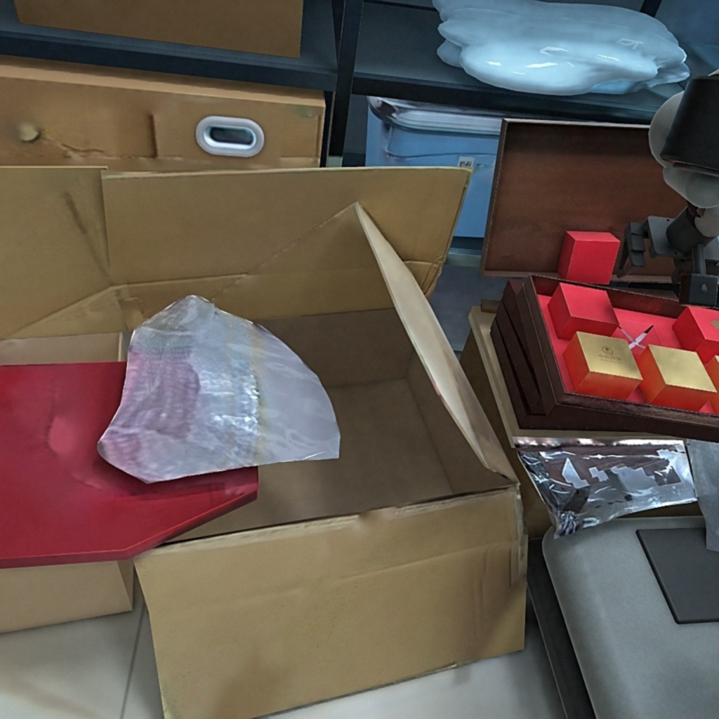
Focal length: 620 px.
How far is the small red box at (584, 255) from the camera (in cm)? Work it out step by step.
Real size ≈ 9.3 cm
Edge pixels: (561, 250), (614, 262)
Size in pixels = sqrt((614 - 561)^2 + (262 - 250)^2) = 54 px
Depth = focal length * real size / size in pixels = 620 * 9.3 / 54 = 106.8 cm
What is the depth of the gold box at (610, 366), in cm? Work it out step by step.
Real size ≈ 10.5 cm
Edge pixels: (563, 360), (639, 371)
Size in pixels = sqrt((639 - 563)^2 + (371 - 360)^2) = 77 px
Depth = focal length * real size / size in pixels = 620 * 10.5 / 77 = 84.5 cm
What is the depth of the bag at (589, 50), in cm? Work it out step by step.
Real size ≈ 40.4 cm
Edge pixels: (445, 40), (685, 57)
Size in pixels = sqrt((685 - 445)^2 + (57 - 40)^2) = 241 px
Depth = focal length * real size / size in pixels = 620 * 40.4 / 241 = 103.9 cm
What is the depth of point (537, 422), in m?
1.03
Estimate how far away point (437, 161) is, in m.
1.11
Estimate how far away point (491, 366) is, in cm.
114.7
